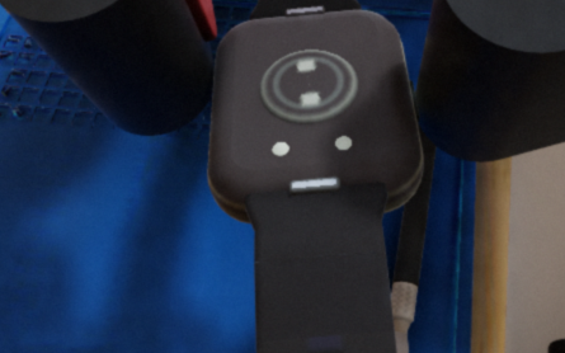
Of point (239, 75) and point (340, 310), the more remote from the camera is point (239, 75).
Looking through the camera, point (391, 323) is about 0.081 metres away.
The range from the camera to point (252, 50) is 0.110 metres.
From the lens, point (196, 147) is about 0.199 metres away.
